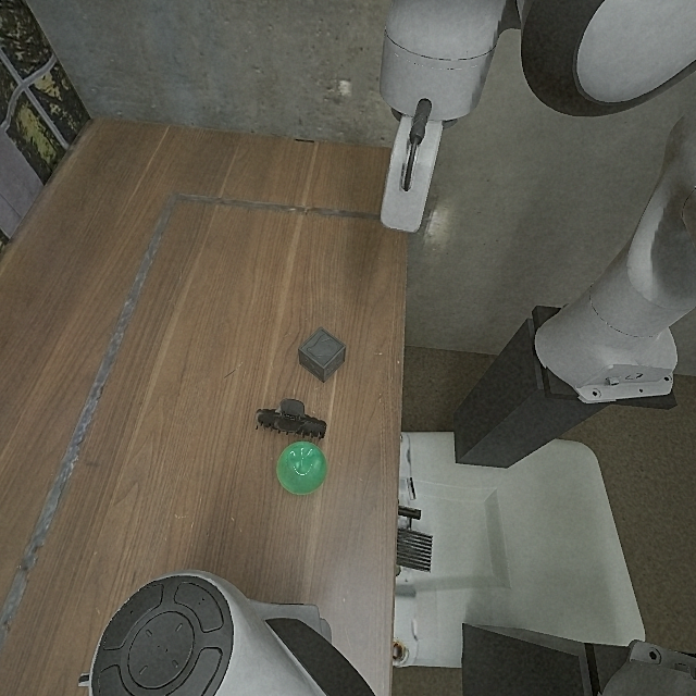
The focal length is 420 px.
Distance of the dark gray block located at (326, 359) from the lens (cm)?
64.2 centimeters.
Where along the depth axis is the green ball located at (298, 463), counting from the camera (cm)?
54.2 centimeters.
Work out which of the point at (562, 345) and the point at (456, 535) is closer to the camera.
The point at (562, 345).
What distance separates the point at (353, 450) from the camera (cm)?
62.7 centimeters.
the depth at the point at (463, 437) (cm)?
107.6 centimeters.
